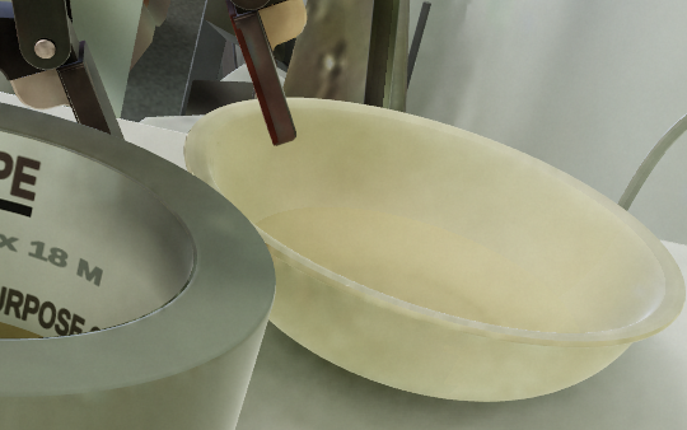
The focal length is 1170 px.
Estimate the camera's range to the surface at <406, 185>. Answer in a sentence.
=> Measured from the camera, the surface at <406, 185> is 16.4 inches away.
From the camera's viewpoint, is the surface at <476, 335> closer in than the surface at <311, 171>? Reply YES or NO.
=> YES
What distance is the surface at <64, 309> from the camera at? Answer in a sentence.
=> The camera is separated from the surface at <64, 309> by 9.5 inches.
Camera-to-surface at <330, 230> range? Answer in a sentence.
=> The surface at <330, 230> lies at roughly 15.6 inches from the camera.
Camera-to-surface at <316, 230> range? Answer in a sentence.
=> The z-distance from the camera to the surface at <316, 230> is 15.5 inches.
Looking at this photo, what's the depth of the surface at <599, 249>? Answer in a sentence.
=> The estimated depth of the surface at <599, 249> from the camera is 15.2 inches.
